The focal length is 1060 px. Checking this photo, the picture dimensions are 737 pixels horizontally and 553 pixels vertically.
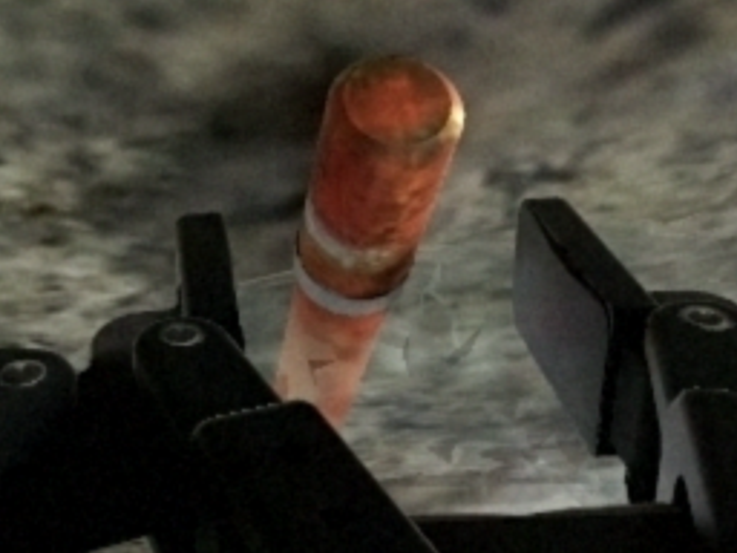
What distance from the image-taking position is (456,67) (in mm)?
153

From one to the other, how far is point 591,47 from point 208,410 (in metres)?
0.08

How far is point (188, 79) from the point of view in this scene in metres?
0.15

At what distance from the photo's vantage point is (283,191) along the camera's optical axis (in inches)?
7.03

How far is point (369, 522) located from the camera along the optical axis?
8.7cm

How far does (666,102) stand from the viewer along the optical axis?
169mm

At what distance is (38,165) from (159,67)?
3.2 cm

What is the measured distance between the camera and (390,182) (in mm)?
141

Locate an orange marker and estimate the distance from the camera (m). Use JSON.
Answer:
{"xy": [344, 321], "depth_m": 0.183}

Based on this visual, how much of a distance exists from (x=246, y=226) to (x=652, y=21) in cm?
7.5

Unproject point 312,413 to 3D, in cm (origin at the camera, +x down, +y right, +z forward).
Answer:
(1.2, -0.6, 10.1)

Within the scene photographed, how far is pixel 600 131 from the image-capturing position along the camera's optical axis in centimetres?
17.4

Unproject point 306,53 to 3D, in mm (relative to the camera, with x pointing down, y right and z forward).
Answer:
(-31, -9, 145)

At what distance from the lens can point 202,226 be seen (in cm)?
15.6
